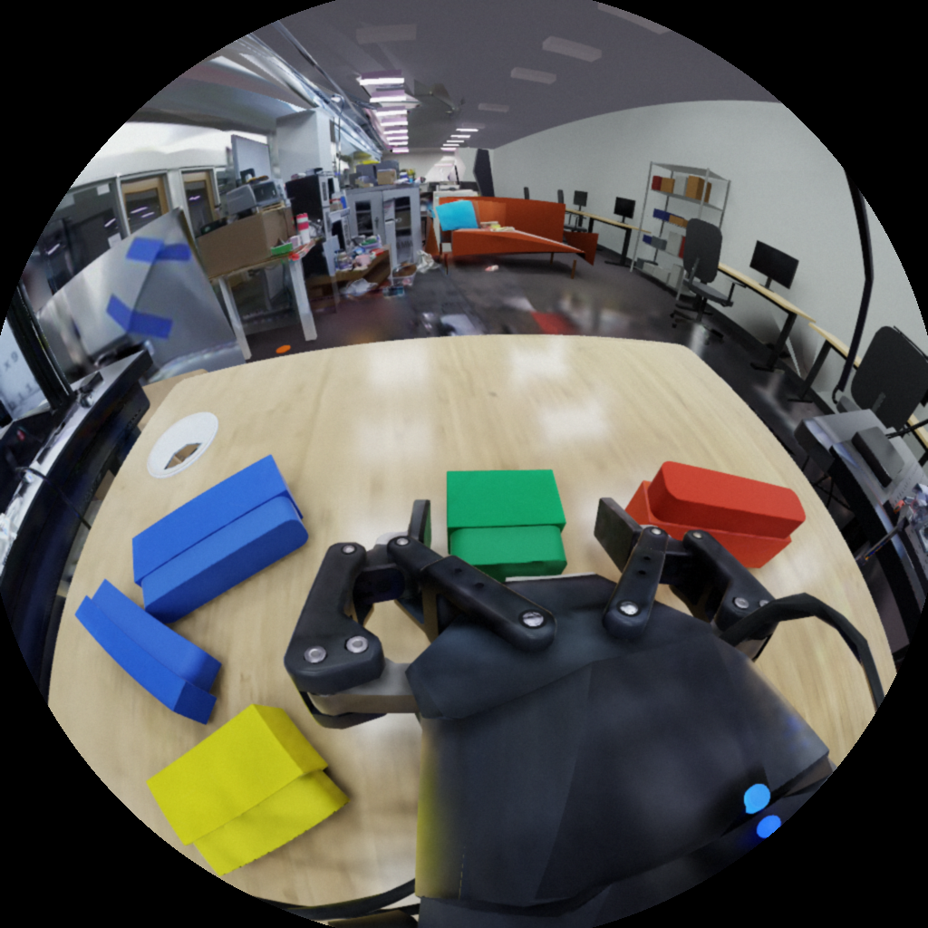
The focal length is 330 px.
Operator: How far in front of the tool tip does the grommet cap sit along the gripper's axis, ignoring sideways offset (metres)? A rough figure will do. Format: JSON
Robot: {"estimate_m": 0.10}
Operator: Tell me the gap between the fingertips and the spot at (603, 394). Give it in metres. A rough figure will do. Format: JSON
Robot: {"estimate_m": 0.20}
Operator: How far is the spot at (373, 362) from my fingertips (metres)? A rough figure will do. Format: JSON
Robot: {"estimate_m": 0.24}
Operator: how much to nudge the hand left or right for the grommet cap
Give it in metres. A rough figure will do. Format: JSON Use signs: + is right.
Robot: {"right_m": -0.29}
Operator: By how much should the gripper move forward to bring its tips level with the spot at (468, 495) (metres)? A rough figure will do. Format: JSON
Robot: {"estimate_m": 0.01}
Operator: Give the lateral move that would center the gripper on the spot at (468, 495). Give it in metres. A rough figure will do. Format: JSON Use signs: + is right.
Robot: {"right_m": -0.02}
